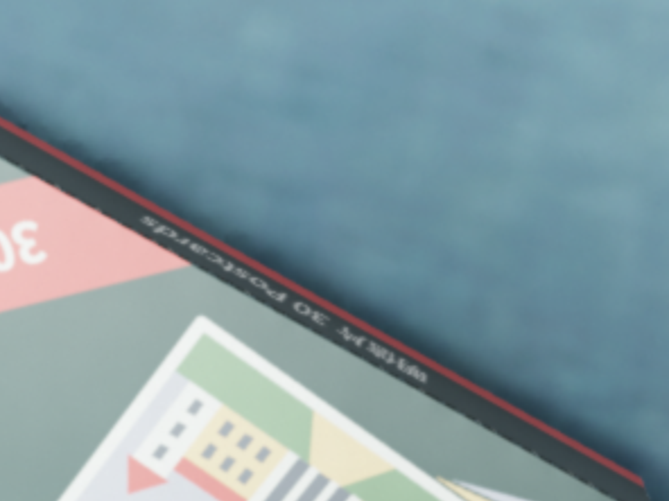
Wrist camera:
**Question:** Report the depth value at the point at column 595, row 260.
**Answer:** The camera sees the point at column 595, row 260 at a depth of 13.9 cm.

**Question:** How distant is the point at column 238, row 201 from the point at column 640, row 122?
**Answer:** Measured point to point, the point at column 640, row 122 and the point at column 238, row 201 are 7.1 cm apart.

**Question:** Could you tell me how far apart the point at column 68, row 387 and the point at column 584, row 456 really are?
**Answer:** The distance of the point at column 68, row 387 from the point at column 584, row 456 is about 8.7 cm.

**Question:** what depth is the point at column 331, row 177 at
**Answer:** Seen from the camera, the point at column 331, row 177 lies at a depth of 14.3 cm.

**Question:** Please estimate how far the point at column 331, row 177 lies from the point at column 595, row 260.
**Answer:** Going straight from the point at column 331, row 177 to the point at column 595, row 260 covers 4.9 cm.

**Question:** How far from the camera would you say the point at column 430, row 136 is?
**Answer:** The camera is separated from the point at column 430, row 136 by 13.9 cm.

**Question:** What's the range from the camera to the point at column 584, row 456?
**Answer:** The point at column 584, row 456 appears at a camera distance of 14.1 cm.

